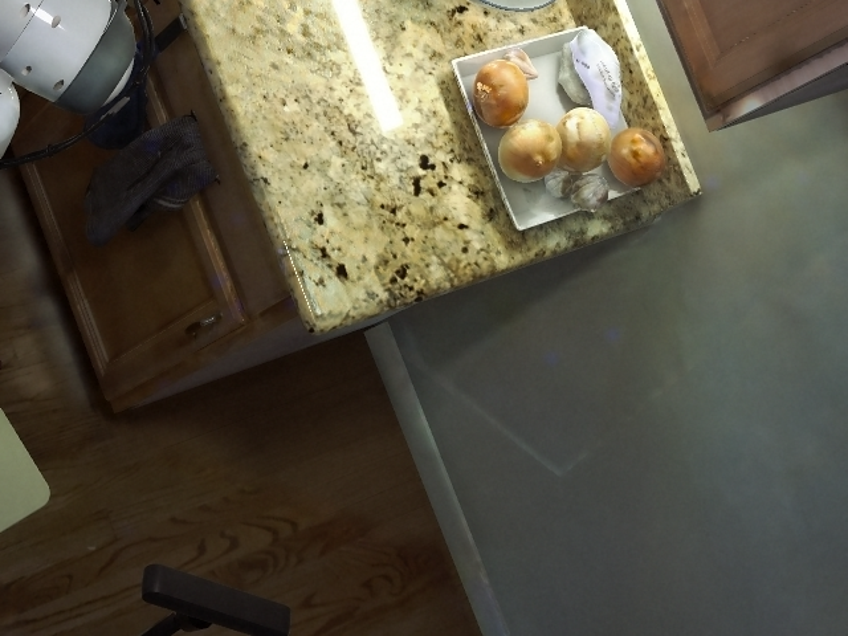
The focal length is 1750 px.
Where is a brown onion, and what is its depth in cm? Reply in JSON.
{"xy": [639, 153], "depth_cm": 261.5}
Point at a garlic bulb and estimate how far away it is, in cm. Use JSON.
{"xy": [598, 188], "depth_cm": 257.9}
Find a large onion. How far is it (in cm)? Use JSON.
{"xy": [517, 151], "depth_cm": 252.0}
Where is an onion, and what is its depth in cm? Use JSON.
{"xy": [579, 149], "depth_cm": 253.9}
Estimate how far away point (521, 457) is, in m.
3.22
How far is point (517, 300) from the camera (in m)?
3.09
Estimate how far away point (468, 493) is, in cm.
339.1
